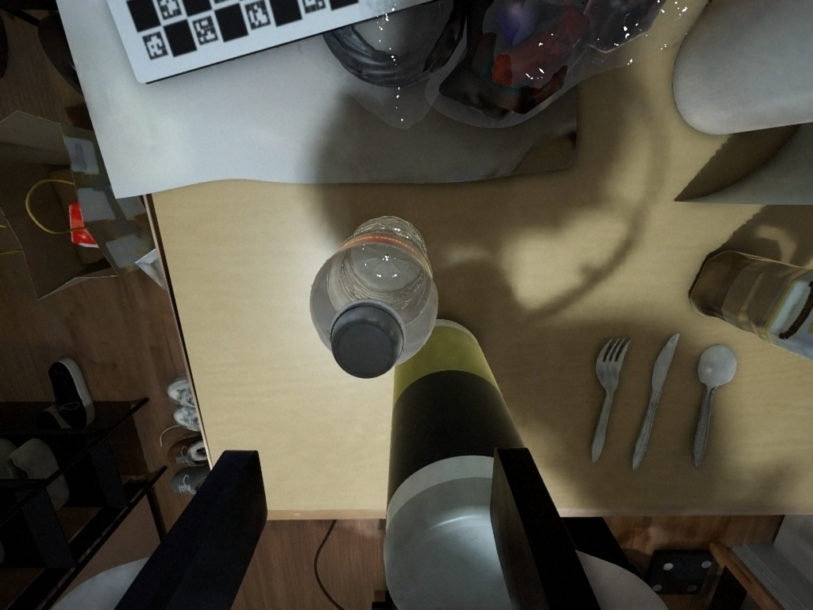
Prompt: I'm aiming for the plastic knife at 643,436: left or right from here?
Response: I'm going with right.

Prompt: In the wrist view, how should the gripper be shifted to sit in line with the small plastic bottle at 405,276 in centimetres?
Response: 1 cm to the right and 3 cm up, roughly.

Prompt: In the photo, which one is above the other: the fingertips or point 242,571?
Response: In the photo, the fingertips are above point 242,571.

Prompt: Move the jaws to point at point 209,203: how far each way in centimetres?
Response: Shift it 16 cm to the left and 6 cm up.

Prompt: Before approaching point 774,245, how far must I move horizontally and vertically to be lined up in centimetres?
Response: 34 cm to the right and 2 cm up, then it's aligned.

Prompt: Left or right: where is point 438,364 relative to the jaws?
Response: Pretty sure it's right.

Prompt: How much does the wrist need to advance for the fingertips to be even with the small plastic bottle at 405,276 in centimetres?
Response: 8 cm along the approach axis.

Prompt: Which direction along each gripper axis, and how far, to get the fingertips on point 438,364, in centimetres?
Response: The TCP reaches point 438,364 after a tool-frame translation of 3 cm to the right, 5 cm down and 16 cm forward.

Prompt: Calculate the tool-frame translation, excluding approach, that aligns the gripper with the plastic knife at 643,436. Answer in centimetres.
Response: The sideways and vertical offset from the gripper's axis to the plastic knife at 643,436 is 26 cm to the right and 18 cm down.

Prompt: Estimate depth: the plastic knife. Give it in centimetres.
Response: I'd say 39 cm.

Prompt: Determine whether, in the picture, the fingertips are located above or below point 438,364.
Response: The fingertips appear below point 438,364 in the picture.

